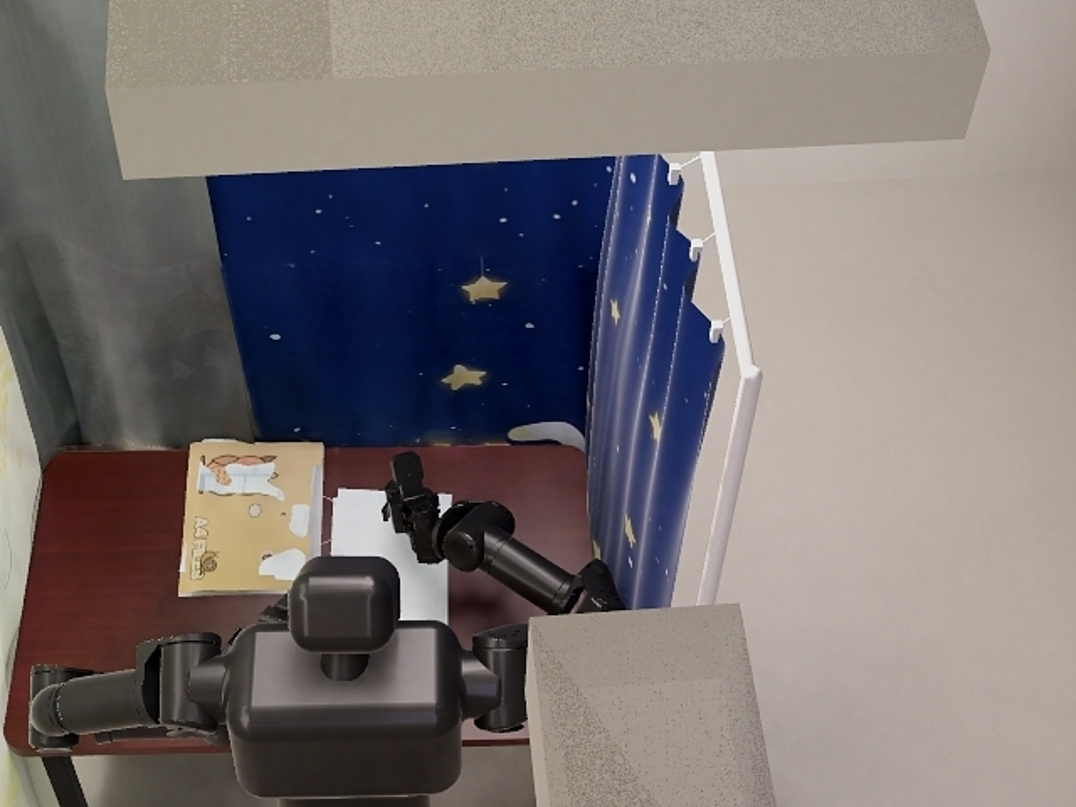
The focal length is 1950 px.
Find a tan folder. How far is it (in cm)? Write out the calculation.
Position in the image: (229, 535)
Opposite edges: (185, 518), (320, 520)
Span in the image = sqrt((320 - 185)^2 + (520 - 518)^2) = 135 px
Real span ≈ 24.1 cm
Depth = focal length * real span / span in the image = 1950 * 24.1 / 135 = 348.1 cm
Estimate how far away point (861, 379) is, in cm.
465.4
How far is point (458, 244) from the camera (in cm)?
314.9
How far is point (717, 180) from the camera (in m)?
2.400
